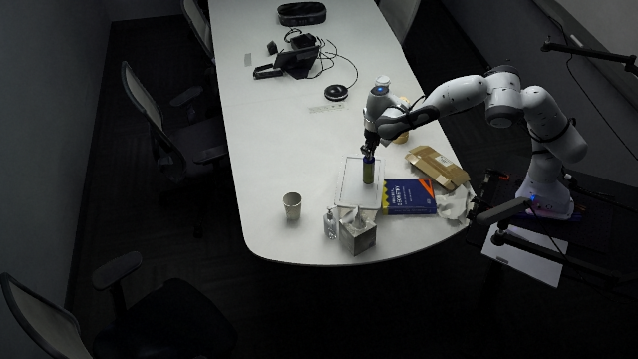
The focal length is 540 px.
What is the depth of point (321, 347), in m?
2.736
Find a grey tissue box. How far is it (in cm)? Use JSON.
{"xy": [356, 245], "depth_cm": 219.9}
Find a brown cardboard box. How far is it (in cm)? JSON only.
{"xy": [448, 175], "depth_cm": 248.1}
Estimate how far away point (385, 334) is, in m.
2.776
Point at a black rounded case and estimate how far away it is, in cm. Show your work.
Pixel: (313, 16)
Edges: (278, 16), (326, 11)
Apparent span = sqrt((326 - 278)**2 + (16 - 11)**2) = 48 px
Physical span ~ 32.8 cm
Distance from the camera = focal length * physical span / apparent span = 540 * 32.8 / 48 = 369.0 cm
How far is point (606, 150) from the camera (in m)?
3.034
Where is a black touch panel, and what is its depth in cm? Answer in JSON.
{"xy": [287, 60], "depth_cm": 315.6}
